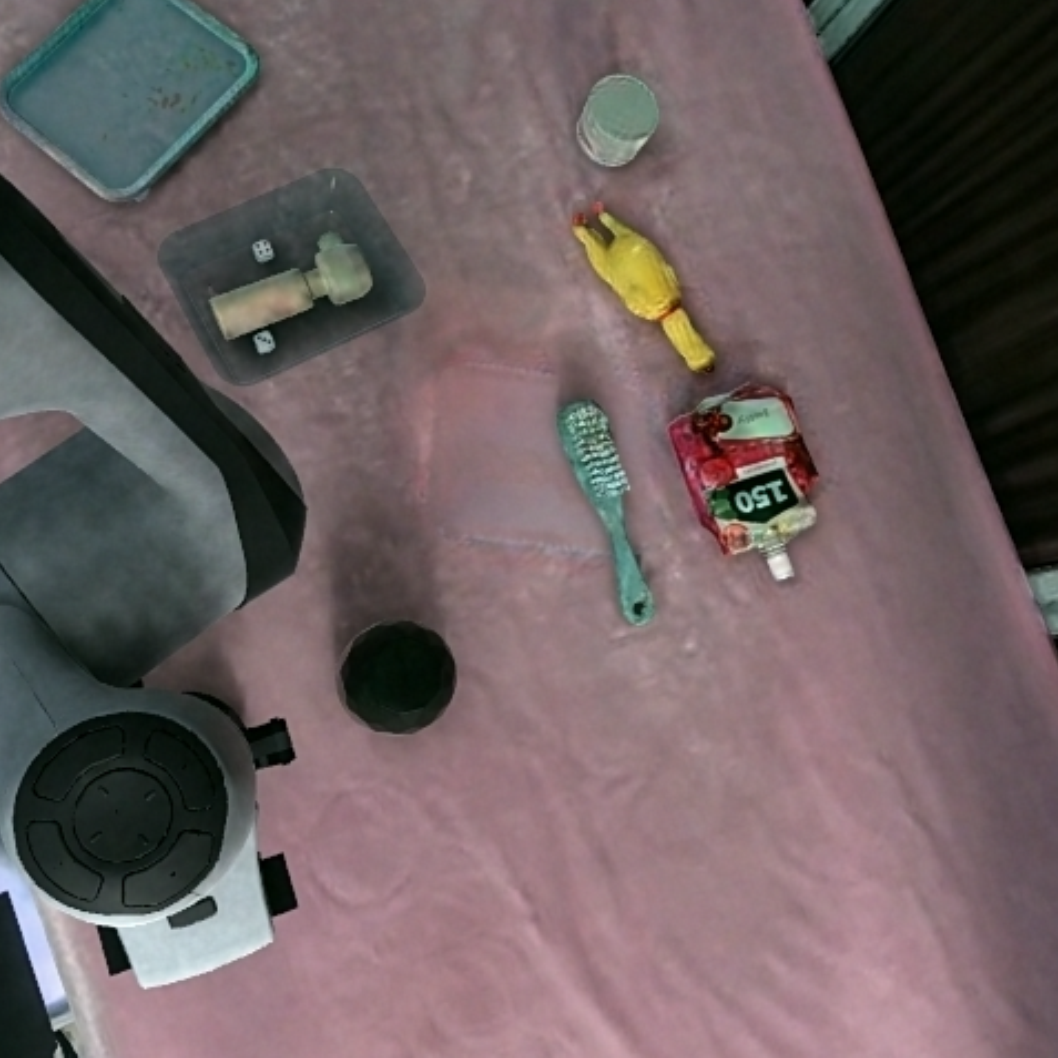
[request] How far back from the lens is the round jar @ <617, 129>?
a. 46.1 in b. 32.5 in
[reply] b. 32.5 in
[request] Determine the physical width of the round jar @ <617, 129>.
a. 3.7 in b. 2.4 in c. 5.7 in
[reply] b. 2.4 in
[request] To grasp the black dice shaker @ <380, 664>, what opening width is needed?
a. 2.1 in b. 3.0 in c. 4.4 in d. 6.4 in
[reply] b. 3.0 in
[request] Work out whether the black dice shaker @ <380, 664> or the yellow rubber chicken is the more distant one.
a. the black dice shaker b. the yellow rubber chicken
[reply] b. the yellow rubber chicken
